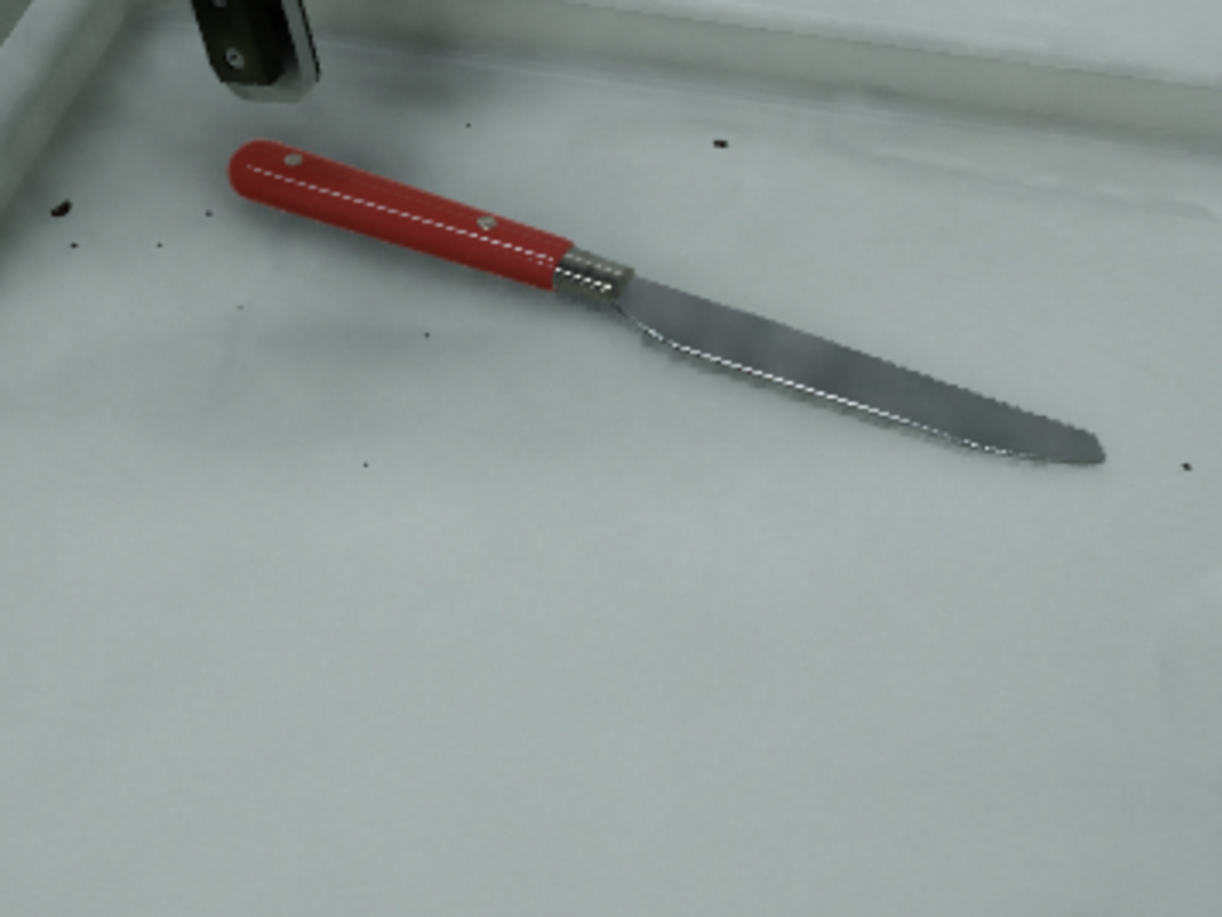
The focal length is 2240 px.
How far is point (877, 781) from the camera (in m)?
0.401
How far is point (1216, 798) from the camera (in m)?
0.402
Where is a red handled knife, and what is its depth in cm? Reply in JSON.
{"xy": [269, 173], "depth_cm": 51.9}
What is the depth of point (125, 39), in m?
0.577
